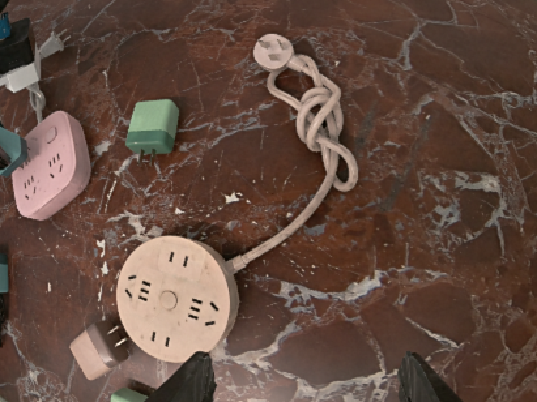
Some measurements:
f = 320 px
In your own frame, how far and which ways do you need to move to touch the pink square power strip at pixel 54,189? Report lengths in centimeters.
24.5 left, 0.1 up, 16.4 forward
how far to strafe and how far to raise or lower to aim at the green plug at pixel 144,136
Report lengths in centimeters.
14.6 left, 3.5 up
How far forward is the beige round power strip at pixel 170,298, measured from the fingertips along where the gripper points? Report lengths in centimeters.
11.2
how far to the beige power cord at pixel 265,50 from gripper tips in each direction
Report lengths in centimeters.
4.2 left, 10.1 up, 24.3 forward
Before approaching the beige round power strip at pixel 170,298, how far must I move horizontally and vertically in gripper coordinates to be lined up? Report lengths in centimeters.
10.7 left, 7.2 down
